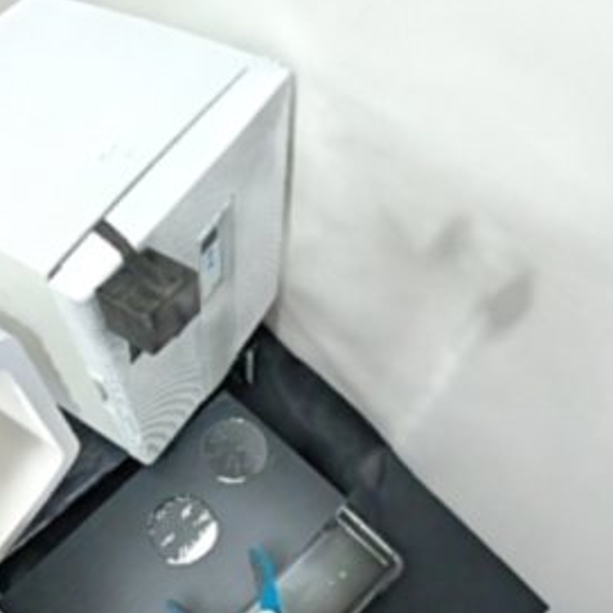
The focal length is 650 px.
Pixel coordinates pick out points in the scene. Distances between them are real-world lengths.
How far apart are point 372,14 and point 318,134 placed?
19.0cm

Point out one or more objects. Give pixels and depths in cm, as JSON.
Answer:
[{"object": "dark grey block", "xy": [143, 312], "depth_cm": 47.7}, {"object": "petri dish", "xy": [192, 530], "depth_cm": 84.7}]

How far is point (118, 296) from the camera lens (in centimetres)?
48.5

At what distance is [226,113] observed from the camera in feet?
1.97

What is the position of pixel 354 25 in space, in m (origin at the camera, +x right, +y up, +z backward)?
(0.054, 0.258, -0.564)

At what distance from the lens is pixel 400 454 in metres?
1.09

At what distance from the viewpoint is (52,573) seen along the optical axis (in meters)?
0.79

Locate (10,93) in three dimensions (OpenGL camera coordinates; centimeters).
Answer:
(-29.9, 23.3, -60.5)

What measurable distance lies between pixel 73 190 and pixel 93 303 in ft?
0.38

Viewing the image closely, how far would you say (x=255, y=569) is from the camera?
76.2 centimetres

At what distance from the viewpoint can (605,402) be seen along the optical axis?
629 mm

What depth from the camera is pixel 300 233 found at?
88.0 cm

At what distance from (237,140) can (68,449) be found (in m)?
0.51

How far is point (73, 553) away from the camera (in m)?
0.81

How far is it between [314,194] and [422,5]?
333 mm
